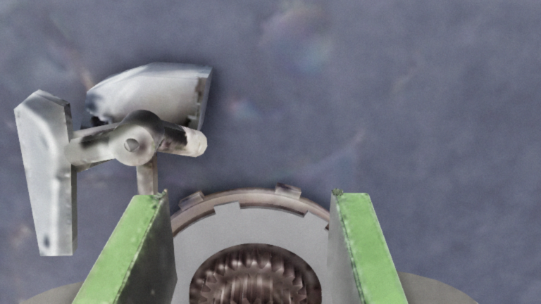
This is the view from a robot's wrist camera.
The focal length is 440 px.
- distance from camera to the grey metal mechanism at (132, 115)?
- Roughly 12.0 centimetres.
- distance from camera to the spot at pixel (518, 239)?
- Roughly 20.9 centimetres.
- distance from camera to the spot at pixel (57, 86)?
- Roughly 17.9 centimetres.
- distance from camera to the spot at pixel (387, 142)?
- Roughly 18.9 centimetres.
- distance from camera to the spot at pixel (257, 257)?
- Roughly 20.0 centimetres.
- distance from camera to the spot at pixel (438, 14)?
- Roughly 16.9 centimetres.
